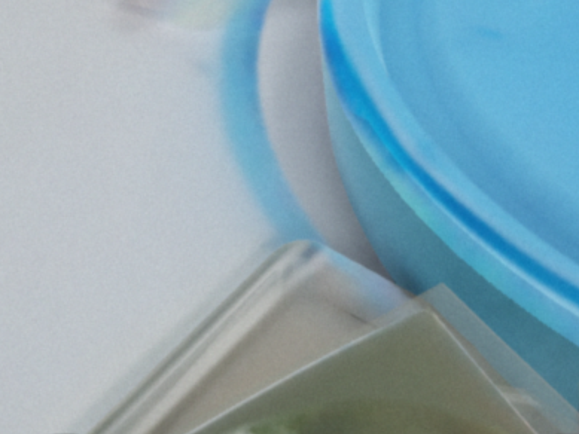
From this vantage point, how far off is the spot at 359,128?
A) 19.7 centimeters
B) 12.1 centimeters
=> A
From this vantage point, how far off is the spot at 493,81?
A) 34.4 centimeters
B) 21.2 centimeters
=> B
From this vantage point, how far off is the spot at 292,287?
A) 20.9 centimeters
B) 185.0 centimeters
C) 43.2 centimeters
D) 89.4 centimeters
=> A
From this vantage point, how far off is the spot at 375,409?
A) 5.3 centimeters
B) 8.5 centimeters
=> B
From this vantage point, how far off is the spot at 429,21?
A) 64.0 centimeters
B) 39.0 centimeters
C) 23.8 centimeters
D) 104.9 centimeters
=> C
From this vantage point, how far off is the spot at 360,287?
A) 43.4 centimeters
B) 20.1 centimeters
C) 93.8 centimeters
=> B
